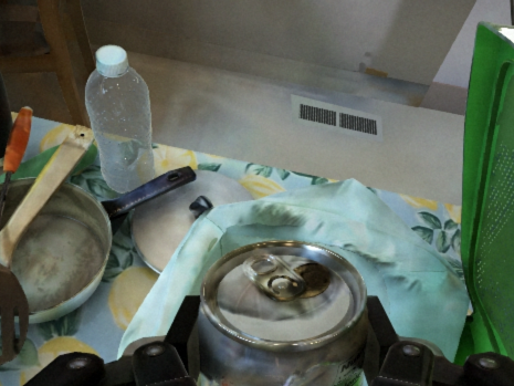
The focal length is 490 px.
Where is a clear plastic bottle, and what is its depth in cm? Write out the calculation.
Location: (125, 97)
Endpoints: (92, 132), (151, 127)
Apparent size = √((151 − 92)² + (132 − 127)²) = 59 px
Physical size ≈ 6.0 cm
Depth = focal length × physical size ÷ apparent size = 490 × 6.0 ÷ 59 = 49.8 cm
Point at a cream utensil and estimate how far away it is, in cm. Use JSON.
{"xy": [61, 164], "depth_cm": 53.6}
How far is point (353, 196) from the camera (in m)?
0.360
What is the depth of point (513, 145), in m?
0.255
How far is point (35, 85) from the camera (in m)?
1.658
